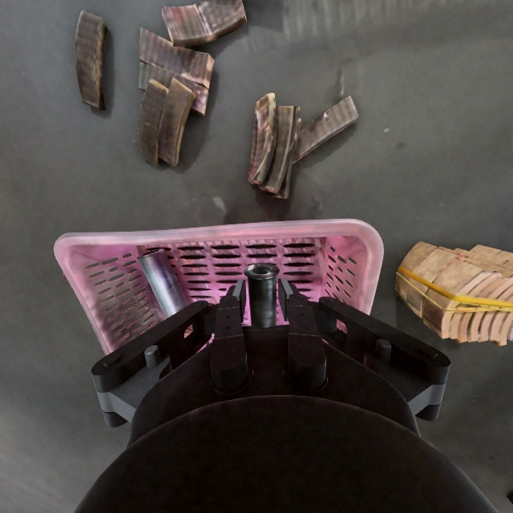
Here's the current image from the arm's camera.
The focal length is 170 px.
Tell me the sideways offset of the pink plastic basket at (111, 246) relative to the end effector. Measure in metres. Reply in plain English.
The left-right offset of the pink plastic basket with respect to the end effector is 0.17 metres left.
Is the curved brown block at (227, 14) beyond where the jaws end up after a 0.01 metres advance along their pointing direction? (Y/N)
Y
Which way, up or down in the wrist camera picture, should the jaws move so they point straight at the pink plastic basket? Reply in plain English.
For the jaws to point directly at the pink plastic basket, the camera frame direction is up.
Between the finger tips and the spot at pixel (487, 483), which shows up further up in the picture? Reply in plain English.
In the picture, the finger tips appear further up.
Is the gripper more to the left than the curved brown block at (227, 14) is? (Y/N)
N
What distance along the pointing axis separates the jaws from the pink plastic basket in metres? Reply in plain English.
The remaining forward travel before the fingers are even with the pink plastic basket is 0.04 metres.
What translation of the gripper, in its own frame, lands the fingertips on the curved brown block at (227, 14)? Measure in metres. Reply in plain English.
Measured from the fingertips in the gripper's frame, the curved brown block at (227, 14) lies 0.03 metres left, 0.23 metres up and 0.03 metres forward.
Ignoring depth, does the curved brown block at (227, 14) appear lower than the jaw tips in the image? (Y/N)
N.
